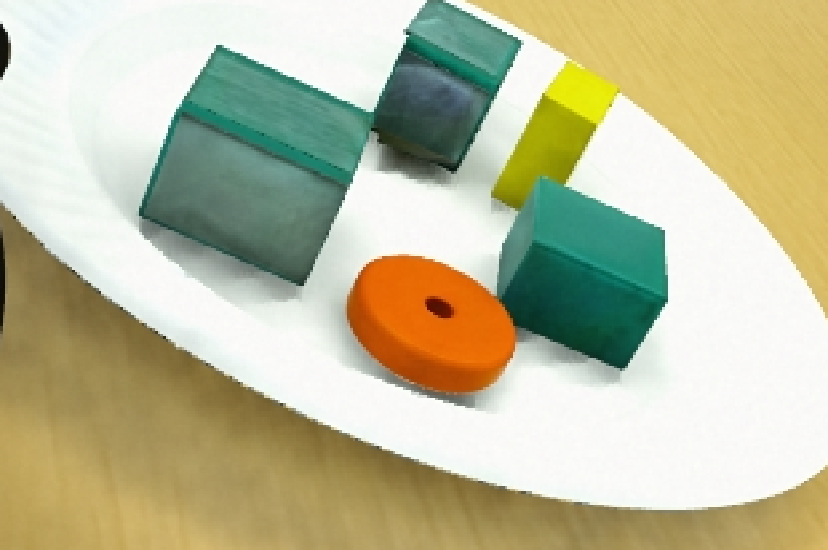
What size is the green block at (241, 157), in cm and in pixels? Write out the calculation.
True size ≈ 3.9 cm
Edge pixels: (168, 125), (344, 202)
Size in pixels = √((344 − 168)² + (202 − 125)²) = 192 px
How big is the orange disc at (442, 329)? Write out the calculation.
True size ≈ 3.6 cm
Edge pixels: (353, 285), (507, 362)
Size in pixels = √((507 − 353)² + (362 − 285)²) = 172 px
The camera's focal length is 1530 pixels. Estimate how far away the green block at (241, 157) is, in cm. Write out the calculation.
Distance from the camera = focal length × true size ÷ size in pixels = 1530 × 3.9 ÷ 192 = 31.1 cm
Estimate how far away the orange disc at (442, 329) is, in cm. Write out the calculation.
Distance from the camera = focal length × true size ÷ size in pixels = 1530 × 3.6 ÷ 172 = 32.0 cm
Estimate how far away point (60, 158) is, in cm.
30.7
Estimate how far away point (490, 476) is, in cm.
26.9
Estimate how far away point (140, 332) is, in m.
0.300
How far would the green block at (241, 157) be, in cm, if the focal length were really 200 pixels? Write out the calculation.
Distance from the camera = focal length × true size ÷ size in pixels = 200 × 3.9 ÷ 192 = 4.1 cm
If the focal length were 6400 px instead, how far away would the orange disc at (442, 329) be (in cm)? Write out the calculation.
Distance from the camera = focal length × true size ÷ size in pixels = 6400 × 3.6 ÷ 172 = 134.0 cm
